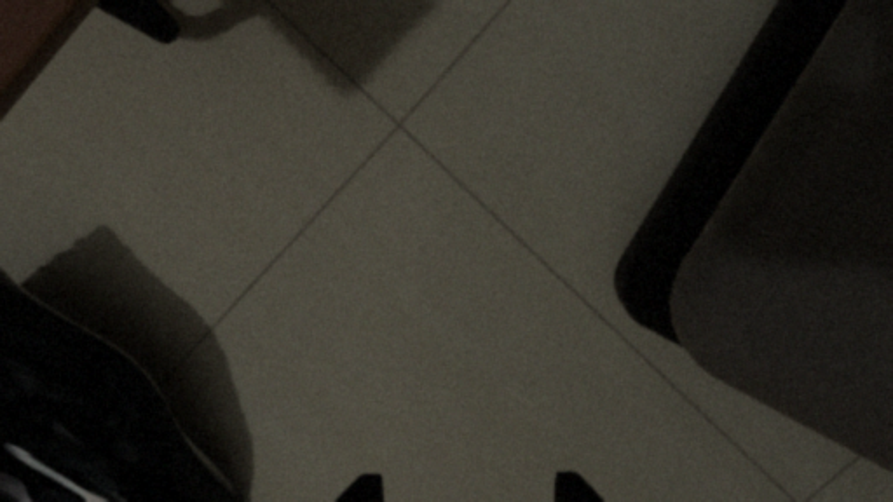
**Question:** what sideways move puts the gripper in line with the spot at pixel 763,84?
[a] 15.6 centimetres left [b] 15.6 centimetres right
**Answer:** b

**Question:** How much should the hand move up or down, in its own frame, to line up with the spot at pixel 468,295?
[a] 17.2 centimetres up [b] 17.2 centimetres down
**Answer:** b

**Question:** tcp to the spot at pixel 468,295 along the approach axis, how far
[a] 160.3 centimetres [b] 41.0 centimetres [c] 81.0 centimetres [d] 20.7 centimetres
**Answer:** b

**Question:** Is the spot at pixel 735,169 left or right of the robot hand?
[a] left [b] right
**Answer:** b

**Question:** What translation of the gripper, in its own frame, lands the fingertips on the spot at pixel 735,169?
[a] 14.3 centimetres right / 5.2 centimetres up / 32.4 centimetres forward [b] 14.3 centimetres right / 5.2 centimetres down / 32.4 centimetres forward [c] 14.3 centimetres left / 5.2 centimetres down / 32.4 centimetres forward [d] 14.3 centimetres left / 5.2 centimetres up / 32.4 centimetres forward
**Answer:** b

